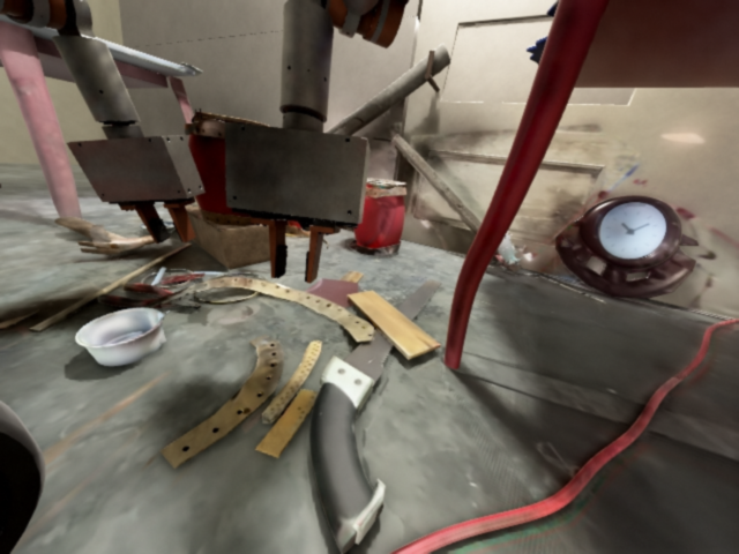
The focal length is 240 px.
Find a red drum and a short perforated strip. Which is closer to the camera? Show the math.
Red drum: pixel (387, 221), depth ≈ 76.3 cm
Short perforated strip: pixel (310, 353), depth ≈ 37.7 cm
Compare the depths: 37.7 < 76.3
Answer: short perforated strip
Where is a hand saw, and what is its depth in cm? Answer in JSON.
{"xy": [344, 403], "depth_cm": 28.3}
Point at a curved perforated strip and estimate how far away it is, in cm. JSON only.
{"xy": [249, 389], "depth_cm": 30.6}
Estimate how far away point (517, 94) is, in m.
0.776
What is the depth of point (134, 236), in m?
0.736
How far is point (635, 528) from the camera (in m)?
0.228
